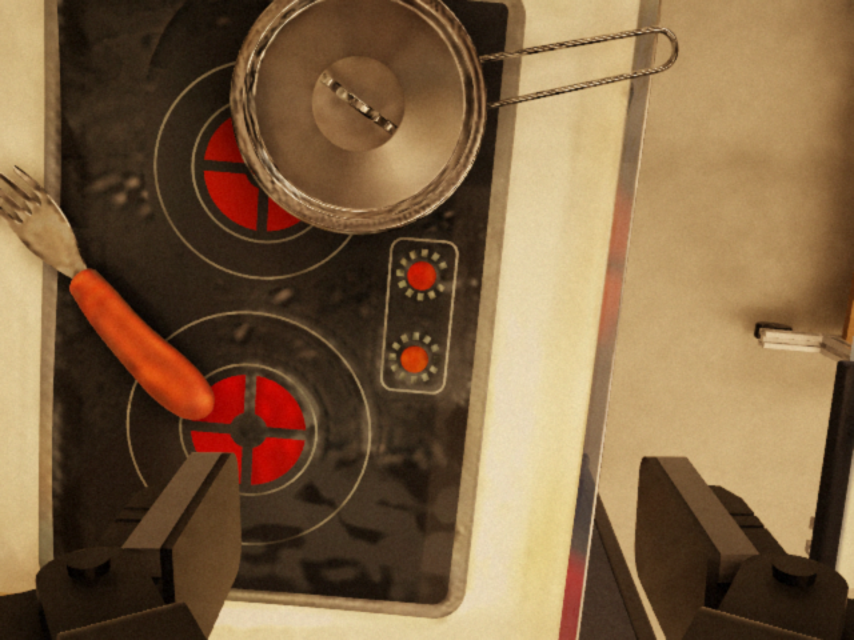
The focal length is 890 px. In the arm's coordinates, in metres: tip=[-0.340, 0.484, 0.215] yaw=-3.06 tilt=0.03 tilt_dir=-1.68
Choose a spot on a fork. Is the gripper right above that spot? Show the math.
Fork: at (164, 376)
Going straight down, the gripper lands at: (432, 289)
Error right in the picture ≈ -0.113 m
Error up in the picture ≈ -0.035 m
Picture right, in the arm's axes = (cos(yaw), sin(yaw)) = (cos(-3.06), sin(-3.06)) = (-0.997, -0.082)
Picture up, in the arm's axes = (-sin(yaw), cos(yaw)) = (0.082, -0.997)
Move = error right * picture right + error up * picture up = -0.113 * (-0.997, -0.082) + (-0.035) * (0.082, -0.997) = (0.110, 0.044) m
Goal = tip + move = (-0.340, 0.484) + (0.110, 0.044) = (-0.230, 0.528) m
Length of the move = sqrt(0.110^2 + 0.044^2) = 0.118 m
Lined up (within 0.02 m)? 0.118 >= 0.02, so no
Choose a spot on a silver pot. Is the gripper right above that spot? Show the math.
Silver pot: at (630, 32)
Going straight down, the gripper lands at: (432, 289)
Error right in the picture ≈ 0.073 m
Error up in the picture ≈ 0.102 m
Picture right, in the arm's axes = (cos(yaw), sin(yaw)) = (cos(-3.06), sin(-3.06)) = (-0.997, -0.082)
Picture up, in the arm's axes = (-sin(yaw), cos(yaw)) = (0.082, -0.997)
Move = error right * picture right + error up * picture up = 0.073 * (-0.997, -0.082) + 0.102 * (0.082, -0.997) = (-0.064, -0.108) m
Goal = tip + move = (-0.340, 0.484) + (-0.064, -0.108) = (-0.404, 0.376) m
Length of the move = sqrt((-0.064)^2 + (-0.108)^2) = 0.126 m
Lined up (within 0.02 m)? 0.126 >= 0.02, so no
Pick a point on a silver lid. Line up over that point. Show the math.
Silver lid: at (382, 100)
Going straight down, the gripper lands at: (432, 289)
Error right in the picture ≈ -0.020 m
Error up in the picture ≈ 0.078 m
Picture right, in the arm's axes = (cos(yaw), sin(yaw)) = (cos(-3.06), sin(-3.06)) = (-0.997, -0.082)
Picture up, in the arm's axes = (-sin(yaw), cos(yaw)) = (0.082, -0.997)
Move = error right * picture right + error up * picture up = -0.020 * (-0.997, -0.082) + 0.078 * (0.082, -0.997) = (0.026, -0.076) m
Goal = tip + move = (-0.340, 0.484) + (0.026, -0.076) = (-0.314, 0.408) m
Length of the move = sqrt(0.026^2 + (-0.076)^2) = 0.080 m
Lined up already (within 0.02 m)? 0.080 >= 0.02, so no
